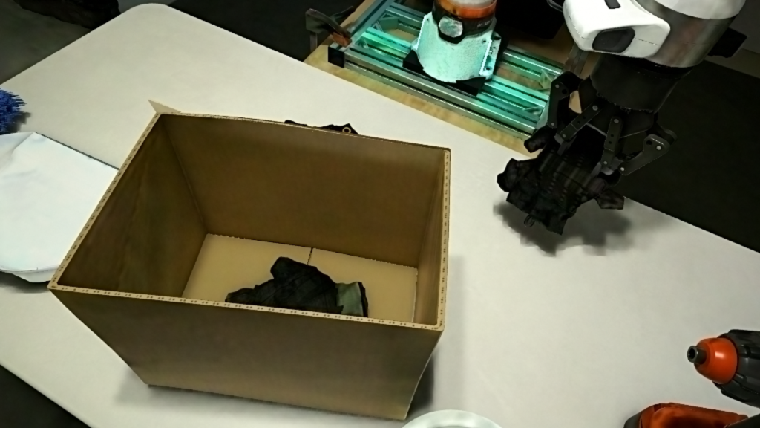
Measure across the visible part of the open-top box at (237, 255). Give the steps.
True span ≈ 28.5 cm
Edges: (81, 230), (446, 290)
Span in the image = √((446 - 81)² + (290 - 230)²) = 370 px
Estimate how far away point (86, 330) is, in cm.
53.9
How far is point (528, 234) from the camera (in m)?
0.670
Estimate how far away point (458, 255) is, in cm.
64.0
